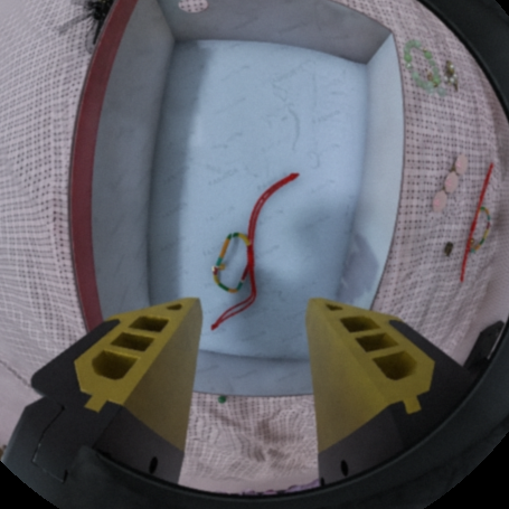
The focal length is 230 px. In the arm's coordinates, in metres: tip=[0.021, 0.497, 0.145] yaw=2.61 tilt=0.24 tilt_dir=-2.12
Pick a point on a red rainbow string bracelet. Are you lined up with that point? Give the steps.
Red rainbow string bracelet: pixel (474, 222)
Where the gripper would land: (252, 249)
Error right in the image ≈ 0.238 m
Error up in the image ≈ 0.021 m
Image right, in the arm's axes = (cos(yaw), sin(yaw)) = (cos(2.61), sin(2.61)) = (-0.862, 0.507)
Image up, in the arm's axes = (-sin(yaw), cos(yaw)) = (-0.507, -0.862)
Move = error right × image right + error up × image up = 0.238 × (-0.862, 0.507) + 0.021 × (-0.507, -0.862) = (-0.216, 0.103) m
New position = tip + move = (0.021, 0.497) + (-0.216, 0.103) = (-0.195, 0.600) m
Length of the move = √((-0.216)² + 0.103²) = 0.239 m
Lined up (within 0.02 m)? 0.239 ≥ 0.02, so no
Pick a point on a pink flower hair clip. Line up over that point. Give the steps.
Pink flower hair clip: pixel (459, 166)
Where the gripper would land: (252, 249)
Error right in the image ≈ 0.196 m
Error up in the image ≈ 0.075 m
Image right, in the arm's axes = (cos(yaw), sin(yaw)) = (cos(2.61), sin(2.61)) = (-0.862, 0.507)
Image up, in the arm's axes = (-sin(yaw), cos(yaw)) = (-0.507, -0.862)
Move = error right × image right + error up × image up = 0.196 × (-0.862, 0.507) + 0.075 × (-0.507, -0.862) = (-0.207, 0.035) m
New position = tip + move = (0.021, 0.497) + (-0.207, 0.035) = (-0.186, 0.532) m
Length of the move = √((-0.207)² + 0.035²) = 0.210 m
Already lined up (within 0.02 m)? 0.210 ≥ 0.02, so no
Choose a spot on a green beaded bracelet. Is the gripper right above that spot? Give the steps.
Green beaded bracelet: pixel (427, 55)
Where the gripper would land: (252, 249)
Error right in the image ≈ 0.168 m
Error up in the image ≈ 0.181 m
Image right, in the arm's axes = (cos(yaw), sin(yaw)) = (cos(2.61), sin(2.61)) = (-0.862, 0.507)
Image up, in the arm's axes = (-sin(yaw), cos(yaw)) = (-0.507, -0.862)
Move = error right × image right + error up × image up = 0.168 × (-0.862, 0.507) + 0.181 × (-0.507, -0.862) = (-0.237, -0.071) m
New position = tip + move = (0.021, 0.497) + (-0.237, -0.071) = (-0.216, 0.426) m
Length of the move = √((-0.237)² + (-0.071)²) = 0.247 m
Lined up (within 0.02 m)? 0.247 ≥ 0.02, so no
